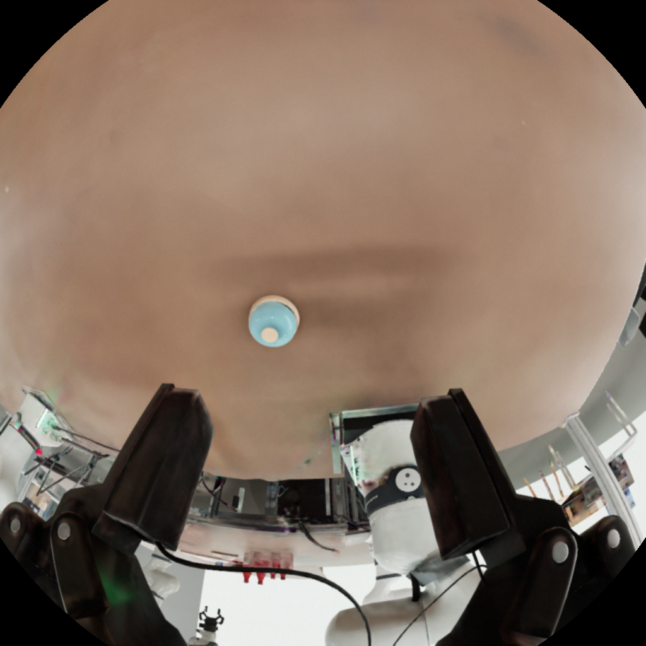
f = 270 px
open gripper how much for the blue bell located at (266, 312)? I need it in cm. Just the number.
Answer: 6.1
